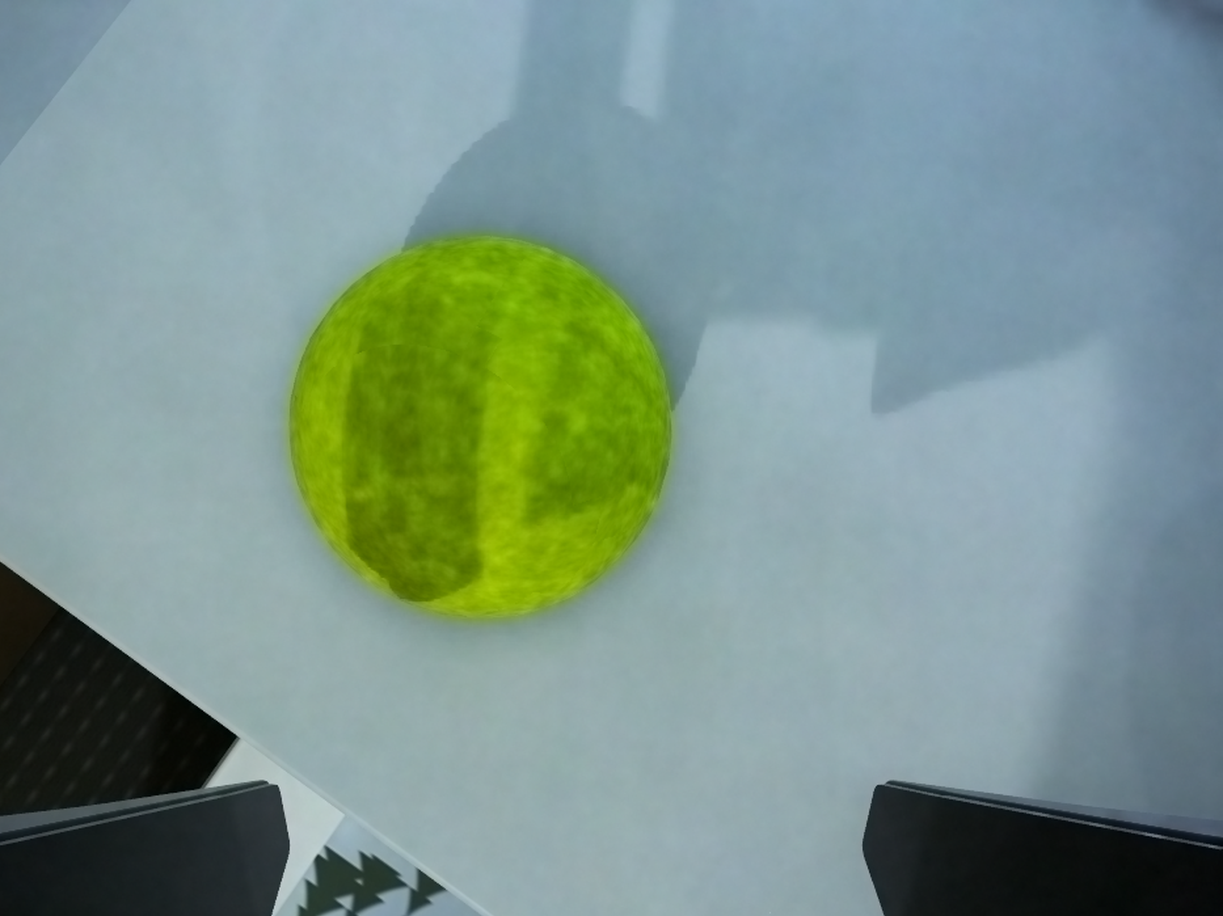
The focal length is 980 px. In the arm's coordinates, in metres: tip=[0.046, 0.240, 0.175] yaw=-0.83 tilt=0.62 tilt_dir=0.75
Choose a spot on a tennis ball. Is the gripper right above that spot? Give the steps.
Tennis ball: at (408, 440)
Where the gripper would land: (567, 732)
Offset right in the image ≈ -0.023 m
Offset up in the image ≈ 0.049 m
Image right, in the arm's axes = (cos(yaw), sin(yaw)) = (cos(-0.83), sin(-0.83)) = (0.675, -0.738)
Image up, in the arm's axes = (-sin(yaw), cos(yaw)) = (0.738, 0.675)
Move = offset right × image right + offset up × image up = -0.023 × (0.675, -0.738) + 0.049 × (0.738, 0.675) = (0.021, 0.050) m
New position = tip + move = (0.046, 0.240) + (0.021, 0.050) = (0.067, 0.290) m
Distance to move = √(0.021² + 0.050²) = 0.054 m
Lined up (within 0.02 m)? 0.054 ≥ 0.02, so no
